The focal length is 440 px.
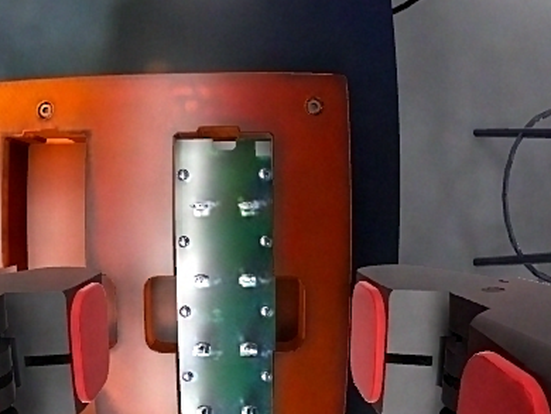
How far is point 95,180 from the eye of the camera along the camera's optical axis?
179 mm

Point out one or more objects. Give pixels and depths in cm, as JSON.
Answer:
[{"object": "green circuit board", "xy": [225, 226], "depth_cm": 18.9}]

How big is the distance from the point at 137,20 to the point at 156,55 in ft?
0.077

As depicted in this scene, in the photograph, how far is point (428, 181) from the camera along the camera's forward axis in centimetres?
101.9

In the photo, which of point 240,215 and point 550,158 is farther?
point 550,158

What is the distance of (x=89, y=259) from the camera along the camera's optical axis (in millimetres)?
179

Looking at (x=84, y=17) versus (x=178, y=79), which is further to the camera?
(x=84, y=17)

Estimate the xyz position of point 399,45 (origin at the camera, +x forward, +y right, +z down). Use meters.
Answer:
(1.010, 0.308, -0.387)

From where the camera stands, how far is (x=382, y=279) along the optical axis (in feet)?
0.424

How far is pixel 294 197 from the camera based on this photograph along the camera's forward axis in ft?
0.615

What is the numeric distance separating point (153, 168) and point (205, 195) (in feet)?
0.083

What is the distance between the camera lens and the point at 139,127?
7.11 inches

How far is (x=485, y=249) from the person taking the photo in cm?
103.8

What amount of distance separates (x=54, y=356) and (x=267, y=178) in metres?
0.114

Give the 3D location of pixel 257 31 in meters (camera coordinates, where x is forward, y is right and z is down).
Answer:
(0.219, -0.008, -0.091)

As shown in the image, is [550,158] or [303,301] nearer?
[303,301]

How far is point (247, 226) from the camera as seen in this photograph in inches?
7.48

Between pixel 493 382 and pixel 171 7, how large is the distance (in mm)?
222
